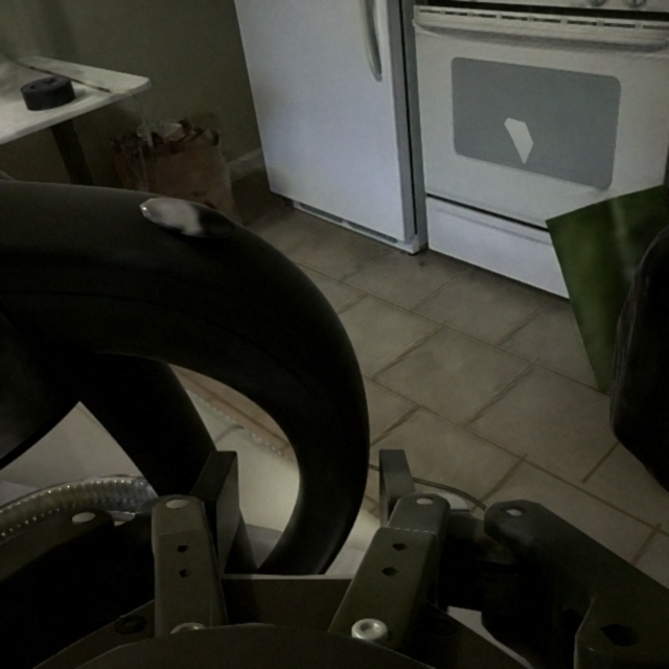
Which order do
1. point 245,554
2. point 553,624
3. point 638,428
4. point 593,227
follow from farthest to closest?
point 593,227 → point 638,428 → point 245,554 → point 553,624

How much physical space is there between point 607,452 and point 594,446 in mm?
31

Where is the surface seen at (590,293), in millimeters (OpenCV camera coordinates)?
(598, -97, 1692)

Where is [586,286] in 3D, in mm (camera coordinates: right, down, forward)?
(589, -111, 1688)

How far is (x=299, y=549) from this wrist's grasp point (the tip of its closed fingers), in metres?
0.044

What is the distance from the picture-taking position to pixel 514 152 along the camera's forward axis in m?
1.937

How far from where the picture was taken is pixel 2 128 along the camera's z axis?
172.9cm

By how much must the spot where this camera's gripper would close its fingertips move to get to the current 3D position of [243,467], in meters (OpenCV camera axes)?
(-0.042, 0.030, 0.186)

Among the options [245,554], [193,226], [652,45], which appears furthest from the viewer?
[652,45]

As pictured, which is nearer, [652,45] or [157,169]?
[652,45]

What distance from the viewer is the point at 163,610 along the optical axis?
0.109 meters

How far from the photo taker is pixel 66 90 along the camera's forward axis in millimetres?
1811

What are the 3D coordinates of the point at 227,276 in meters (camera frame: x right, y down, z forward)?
(-0.026, -0.014, 0.174)

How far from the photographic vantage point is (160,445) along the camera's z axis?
0.205 m

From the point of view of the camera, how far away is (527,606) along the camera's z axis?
0.150 m

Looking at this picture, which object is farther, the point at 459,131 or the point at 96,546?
the point at 459,131

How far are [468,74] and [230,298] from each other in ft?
6.313

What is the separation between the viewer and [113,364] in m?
0.193

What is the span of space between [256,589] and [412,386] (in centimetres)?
176.0

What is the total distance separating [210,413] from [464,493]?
47.44 inches

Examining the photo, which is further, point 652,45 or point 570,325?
point 570,325

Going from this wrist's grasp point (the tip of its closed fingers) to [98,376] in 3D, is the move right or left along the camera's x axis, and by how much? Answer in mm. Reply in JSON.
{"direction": "left", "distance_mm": 54}

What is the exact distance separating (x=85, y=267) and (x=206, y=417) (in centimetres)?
26.6

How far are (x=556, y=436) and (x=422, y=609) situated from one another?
5.340 feet

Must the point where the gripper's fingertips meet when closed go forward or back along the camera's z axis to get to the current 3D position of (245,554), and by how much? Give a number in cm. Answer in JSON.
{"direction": "forward", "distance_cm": 4.7}

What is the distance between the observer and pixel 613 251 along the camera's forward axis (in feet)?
5.475

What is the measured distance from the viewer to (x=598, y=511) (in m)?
1.471
